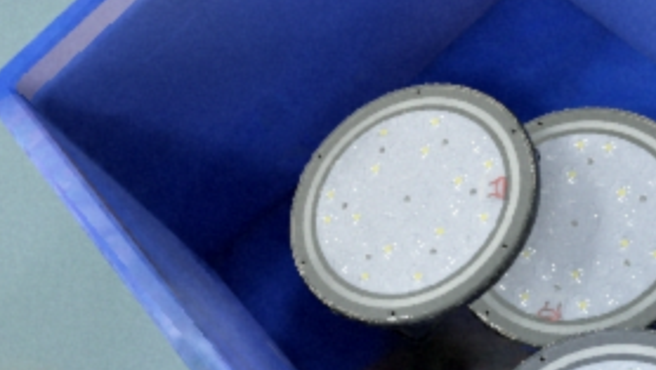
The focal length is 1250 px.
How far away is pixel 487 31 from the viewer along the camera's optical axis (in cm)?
110.6

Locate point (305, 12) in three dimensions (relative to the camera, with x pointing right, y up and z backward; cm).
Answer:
(-1.8, 13.4, -98.5)

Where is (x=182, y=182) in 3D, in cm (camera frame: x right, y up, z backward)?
(-11.9, 0.2, -101.8)

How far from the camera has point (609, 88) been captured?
3.388 feet

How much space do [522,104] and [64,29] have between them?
0.399 m

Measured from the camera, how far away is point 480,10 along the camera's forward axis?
1.112 m

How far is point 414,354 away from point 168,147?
25.5cm

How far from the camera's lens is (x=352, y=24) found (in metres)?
1.025

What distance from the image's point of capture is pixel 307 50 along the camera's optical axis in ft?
3.321

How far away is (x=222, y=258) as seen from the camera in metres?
1.100

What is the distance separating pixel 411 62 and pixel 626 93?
18.8cm

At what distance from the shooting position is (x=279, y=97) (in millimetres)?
1026

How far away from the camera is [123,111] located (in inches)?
36.77

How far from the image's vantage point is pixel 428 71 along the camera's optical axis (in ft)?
3.642

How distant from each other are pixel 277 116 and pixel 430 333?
0.234 m

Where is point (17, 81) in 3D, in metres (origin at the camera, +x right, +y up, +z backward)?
(-0.213, 0.071, -0.857)
